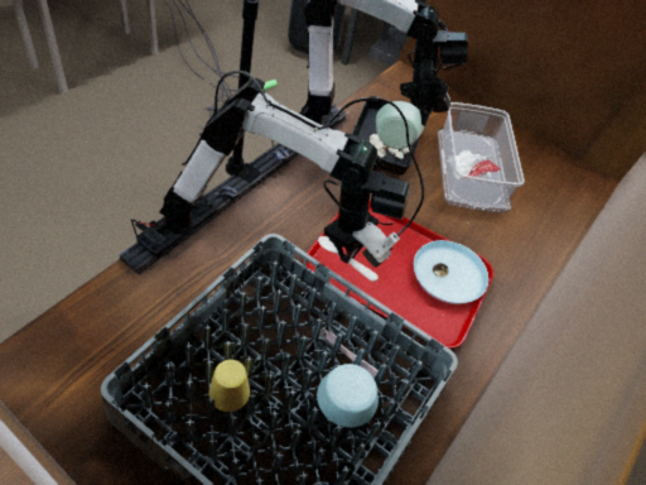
The gray dishwasher rack at <438, 359> appears at a camera distance of 116.8cm.
Measured from the camera, the light blue bowl at <343, 399> is 104.6cm away.
Measured from the camera, the yellow cup at <232, 382> is 101.2cm away.
